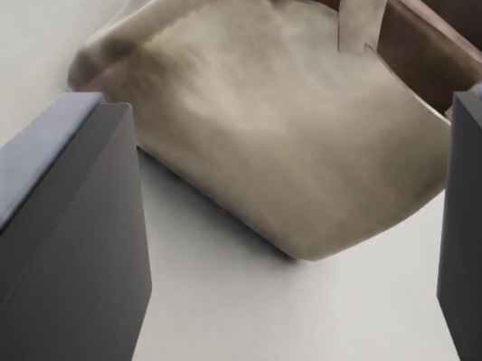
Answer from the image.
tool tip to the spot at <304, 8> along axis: 10 inches.
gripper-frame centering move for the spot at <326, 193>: The in-plane displacement from the gripper axis to the spot at <326, 193> amounts to 1 inch to the right and 6 inches down.
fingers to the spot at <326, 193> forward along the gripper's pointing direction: 13 inches.
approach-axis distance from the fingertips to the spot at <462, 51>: 14 inches.
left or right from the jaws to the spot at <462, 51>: Right.
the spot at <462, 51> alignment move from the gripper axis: The gripper should go 4 inches to the right and 3 inches down.
